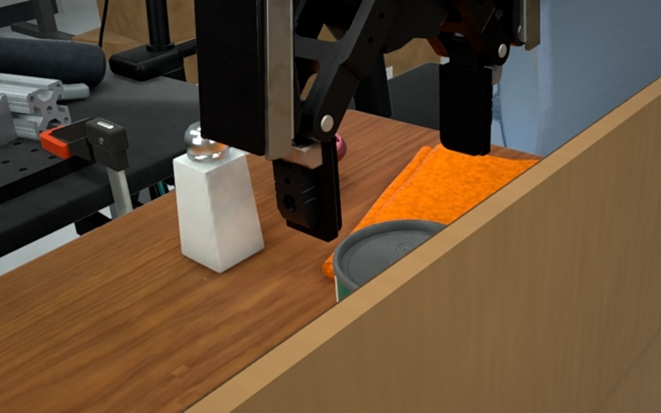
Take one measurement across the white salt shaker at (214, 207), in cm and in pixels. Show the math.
Physical span: about 8.4 cm
Edges: (196, 122), (227, 269)
Span in pixels = sqrt((227 - 196)^2 + (269 - 122)^2) = 150 px
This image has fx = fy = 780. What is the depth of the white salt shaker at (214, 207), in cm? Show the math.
Depth = focal length * physical span / span in pixels = 780 * 8.4 / 150 = 43.7 cm
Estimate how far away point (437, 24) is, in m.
0.286
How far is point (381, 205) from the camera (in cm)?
47.1
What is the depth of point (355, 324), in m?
0.103
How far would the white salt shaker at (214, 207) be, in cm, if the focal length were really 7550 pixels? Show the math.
Depth = focal length * physical span / span in pixels = 7550 * 8.4 / 150 = 422.8 cm
